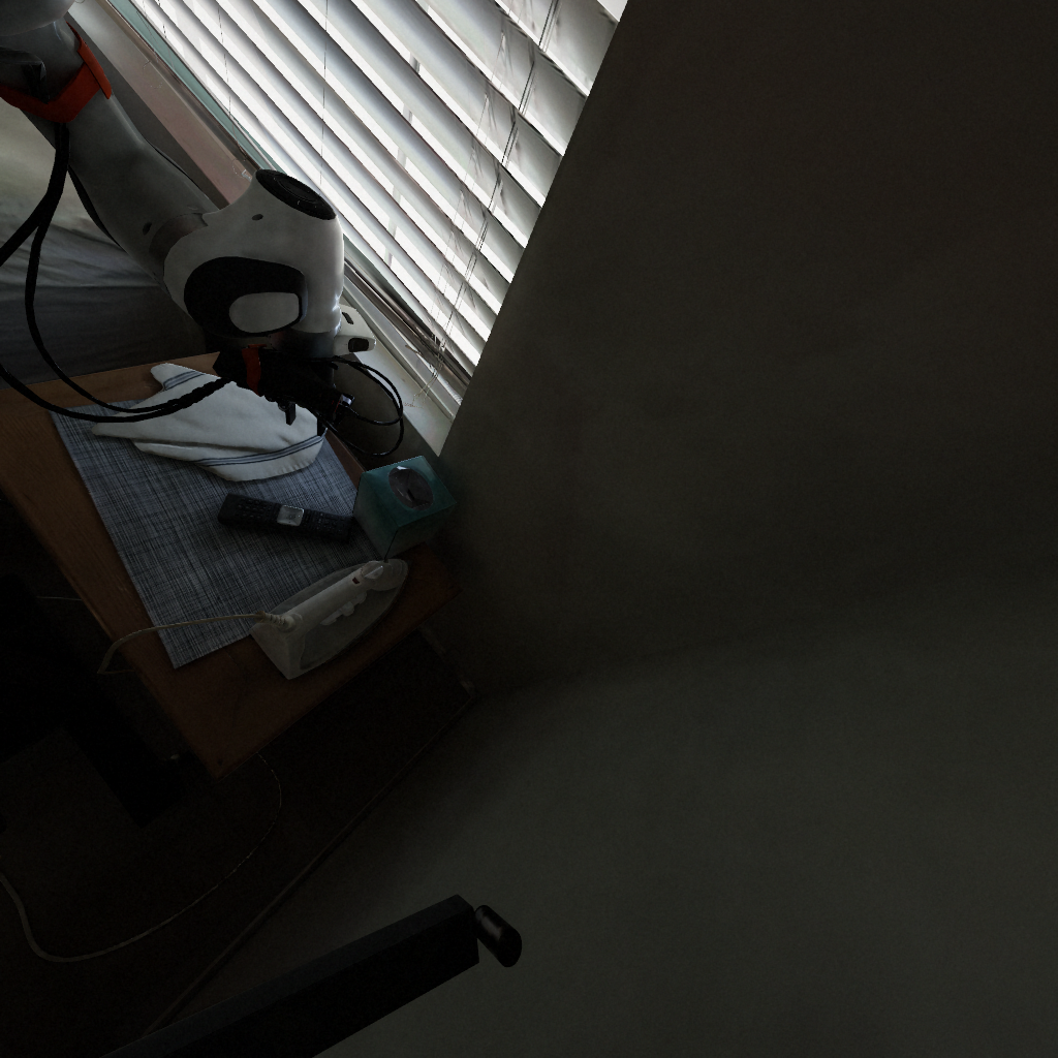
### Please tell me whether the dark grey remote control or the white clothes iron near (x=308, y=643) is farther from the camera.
dark grey remote control

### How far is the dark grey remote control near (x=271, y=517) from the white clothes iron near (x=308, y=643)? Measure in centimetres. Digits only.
22.7

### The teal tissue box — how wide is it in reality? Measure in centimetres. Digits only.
16.7

